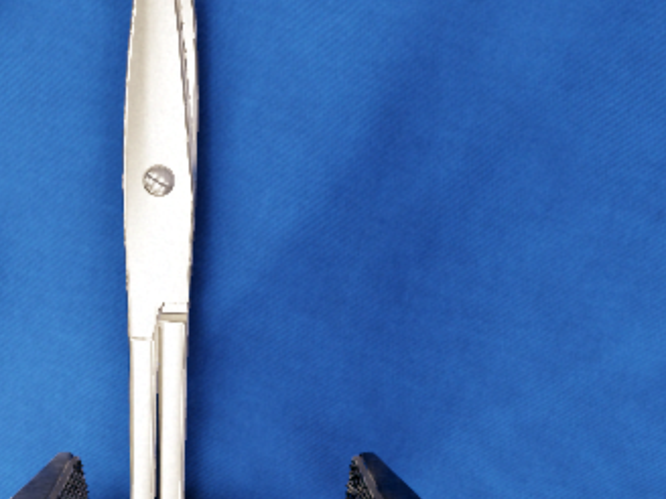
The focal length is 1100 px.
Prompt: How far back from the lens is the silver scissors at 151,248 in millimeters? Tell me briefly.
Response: Its depth is about 172 mm.

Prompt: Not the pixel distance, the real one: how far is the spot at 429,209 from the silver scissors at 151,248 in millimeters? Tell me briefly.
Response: Close to 45 mm.

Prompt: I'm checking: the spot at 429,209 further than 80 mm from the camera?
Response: yes

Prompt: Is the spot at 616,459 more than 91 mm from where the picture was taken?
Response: yes

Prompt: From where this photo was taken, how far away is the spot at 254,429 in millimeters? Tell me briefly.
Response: The spot at 254,429 sits about 192 mm away.

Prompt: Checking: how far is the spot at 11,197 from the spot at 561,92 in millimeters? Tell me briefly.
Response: It's about 88 mm.

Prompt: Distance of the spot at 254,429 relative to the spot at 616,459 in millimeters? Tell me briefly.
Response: Best guess: 63 mm.

